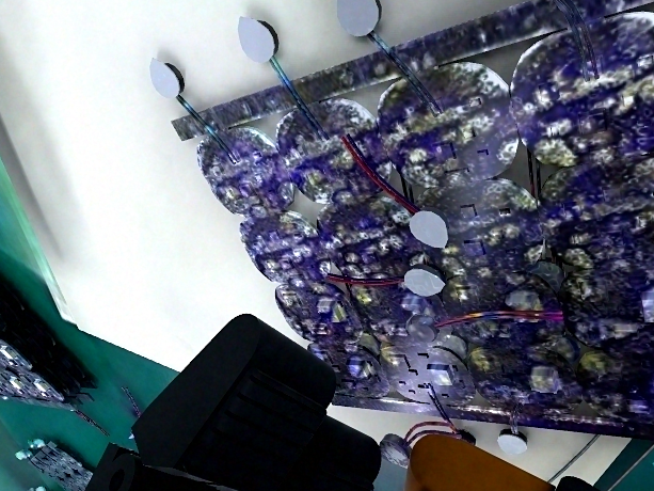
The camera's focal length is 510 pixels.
**How far does the camera sit from the motor seen at [397, 453], in mm?**
117 millimeters

**Report the point-to-point distance between the spot at [338, 365] and the motor seen at [397, 453]. Report lengths in mm.**
44 millimeters

**Between the spot at [93, 21] and the spot at [27, 314], how far is it, in mm?**
175 millimeters

**Could you estimate how far the spot at [260, 2] is from the camera, in mm?**
100 millimeters

